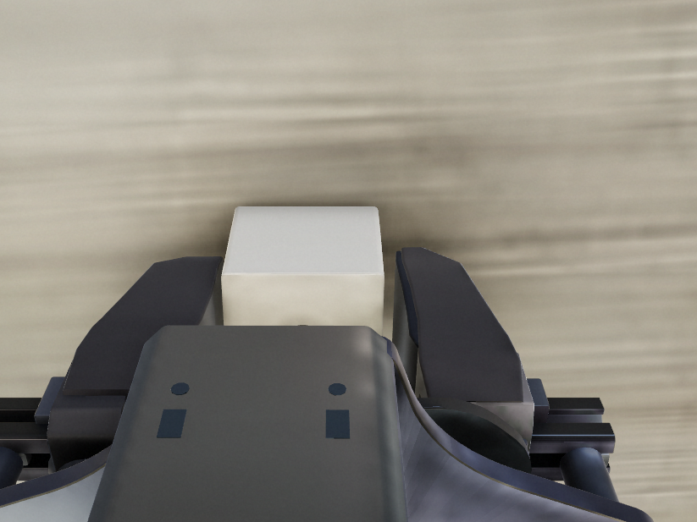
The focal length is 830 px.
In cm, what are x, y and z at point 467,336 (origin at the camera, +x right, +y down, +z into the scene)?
(1.9, 1.2, 13.5)

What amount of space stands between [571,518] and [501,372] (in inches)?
0.95

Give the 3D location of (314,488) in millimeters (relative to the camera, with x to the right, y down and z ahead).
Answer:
(-3, 21, 76)

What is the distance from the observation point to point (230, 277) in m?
0.146

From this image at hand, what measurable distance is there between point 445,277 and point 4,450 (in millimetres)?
80

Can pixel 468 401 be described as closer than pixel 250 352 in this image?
No

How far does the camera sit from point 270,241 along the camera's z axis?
6.12 inches

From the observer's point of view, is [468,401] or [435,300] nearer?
[468,401]

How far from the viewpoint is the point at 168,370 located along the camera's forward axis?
0.296ft

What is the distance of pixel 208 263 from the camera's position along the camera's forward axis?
0.158 meters

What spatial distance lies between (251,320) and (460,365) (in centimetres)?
4.2

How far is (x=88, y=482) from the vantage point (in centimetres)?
10.6

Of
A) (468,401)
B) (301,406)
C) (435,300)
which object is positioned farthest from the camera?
(435,300)

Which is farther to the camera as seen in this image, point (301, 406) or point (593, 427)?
point (593, 427)

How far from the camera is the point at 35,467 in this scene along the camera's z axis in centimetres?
13.0

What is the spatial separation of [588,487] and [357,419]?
0.054 metres

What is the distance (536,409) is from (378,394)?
0.051 m

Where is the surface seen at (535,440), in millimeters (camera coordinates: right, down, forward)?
(29, 27, 128)

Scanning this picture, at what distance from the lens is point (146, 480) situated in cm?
7.7

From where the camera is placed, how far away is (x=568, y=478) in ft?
0.413

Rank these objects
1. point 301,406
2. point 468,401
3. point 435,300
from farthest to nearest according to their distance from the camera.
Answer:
point 435,300
point 468,401
point 301,406

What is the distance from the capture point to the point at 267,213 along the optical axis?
0.542ft

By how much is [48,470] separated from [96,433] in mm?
13
